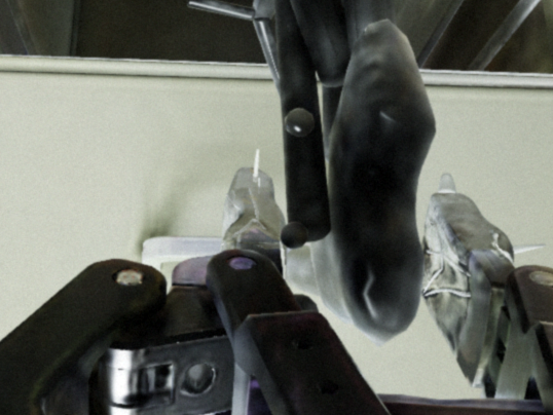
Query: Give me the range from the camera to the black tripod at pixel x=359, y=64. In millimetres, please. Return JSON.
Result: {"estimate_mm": 130}
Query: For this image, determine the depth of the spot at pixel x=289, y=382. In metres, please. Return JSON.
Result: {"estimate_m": 0.090}
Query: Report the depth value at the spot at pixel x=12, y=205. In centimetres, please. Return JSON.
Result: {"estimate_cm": 33.6}
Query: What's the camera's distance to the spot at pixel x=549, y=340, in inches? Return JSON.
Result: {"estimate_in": 4.1}
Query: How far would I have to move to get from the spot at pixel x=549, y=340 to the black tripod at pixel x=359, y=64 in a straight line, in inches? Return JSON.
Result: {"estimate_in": 2.1}
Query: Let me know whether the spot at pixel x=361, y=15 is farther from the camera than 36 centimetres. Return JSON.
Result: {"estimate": false}
